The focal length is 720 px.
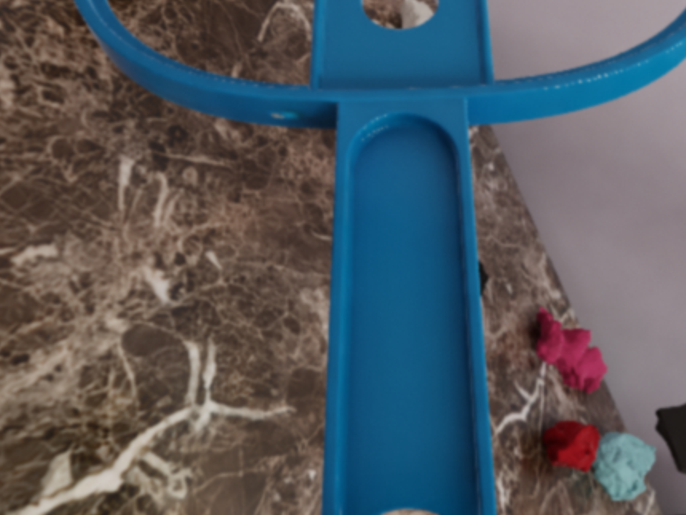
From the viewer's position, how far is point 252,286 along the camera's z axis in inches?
12.27

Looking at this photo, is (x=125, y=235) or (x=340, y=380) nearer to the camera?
(x=340, y=380)

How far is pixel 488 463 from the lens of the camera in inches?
3.11

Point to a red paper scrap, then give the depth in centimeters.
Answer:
[565, 450], 46.0 centimeters

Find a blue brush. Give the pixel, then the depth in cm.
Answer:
(409, 141), 9.8 cm

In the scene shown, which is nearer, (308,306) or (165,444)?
(165,444)

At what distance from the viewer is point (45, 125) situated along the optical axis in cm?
25.7

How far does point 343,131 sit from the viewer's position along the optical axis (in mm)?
96

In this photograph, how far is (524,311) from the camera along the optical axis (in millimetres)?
521

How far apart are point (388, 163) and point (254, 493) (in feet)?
0.688

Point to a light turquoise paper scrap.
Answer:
(621, 480)

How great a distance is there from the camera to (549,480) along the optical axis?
1.524 feet

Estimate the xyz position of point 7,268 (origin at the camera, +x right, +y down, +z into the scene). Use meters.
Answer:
(-0.103, 0.003, 0.230)

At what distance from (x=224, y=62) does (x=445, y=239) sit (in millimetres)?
277

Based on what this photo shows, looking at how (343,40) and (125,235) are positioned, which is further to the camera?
(125,235)

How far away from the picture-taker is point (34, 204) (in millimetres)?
244

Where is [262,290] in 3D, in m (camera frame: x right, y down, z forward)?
(-0.034, 0.014, 0.315)

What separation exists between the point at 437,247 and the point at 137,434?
0.184 meters

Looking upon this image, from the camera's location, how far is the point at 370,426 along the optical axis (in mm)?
84
